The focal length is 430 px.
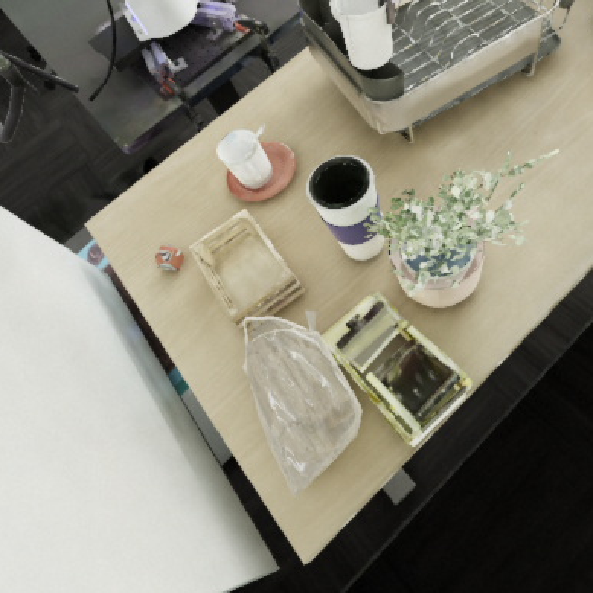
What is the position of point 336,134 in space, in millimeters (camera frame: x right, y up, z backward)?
(81, 307, -783)

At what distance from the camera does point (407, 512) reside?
3.907ft

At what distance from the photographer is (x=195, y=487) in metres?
0.660

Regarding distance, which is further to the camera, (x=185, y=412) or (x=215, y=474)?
(x=185, y=412)

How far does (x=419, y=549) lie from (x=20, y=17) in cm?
202.2

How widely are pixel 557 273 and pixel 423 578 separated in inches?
37.59

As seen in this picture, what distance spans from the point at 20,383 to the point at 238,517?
1.229 ft

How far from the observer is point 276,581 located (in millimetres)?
1252

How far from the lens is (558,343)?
119.8 centimetres

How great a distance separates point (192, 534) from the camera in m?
0.567

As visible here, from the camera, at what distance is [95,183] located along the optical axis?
2171mm

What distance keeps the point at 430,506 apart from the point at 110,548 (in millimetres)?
978

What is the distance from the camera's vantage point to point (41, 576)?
365 mm

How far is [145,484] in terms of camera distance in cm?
56.3

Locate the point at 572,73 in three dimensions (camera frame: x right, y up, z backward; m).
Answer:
(0.485, 0.390, -0.659)

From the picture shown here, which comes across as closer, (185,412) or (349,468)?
(349,468)

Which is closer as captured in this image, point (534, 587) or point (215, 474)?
point (215, 474)
